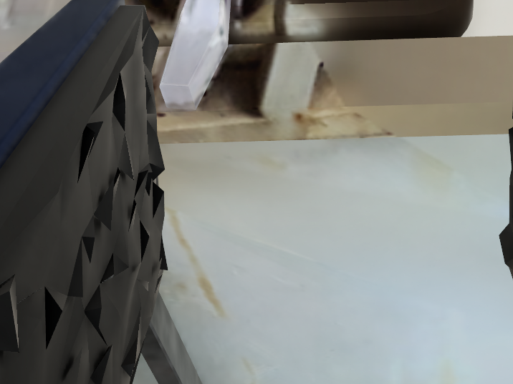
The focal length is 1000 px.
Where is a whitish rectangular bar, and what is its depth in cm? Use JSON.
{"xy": [198, 23], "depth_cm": 53.3}
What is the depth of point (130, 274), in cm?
7.3
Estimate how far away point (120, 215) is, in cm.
7.0
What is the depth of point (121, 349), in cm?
7.1
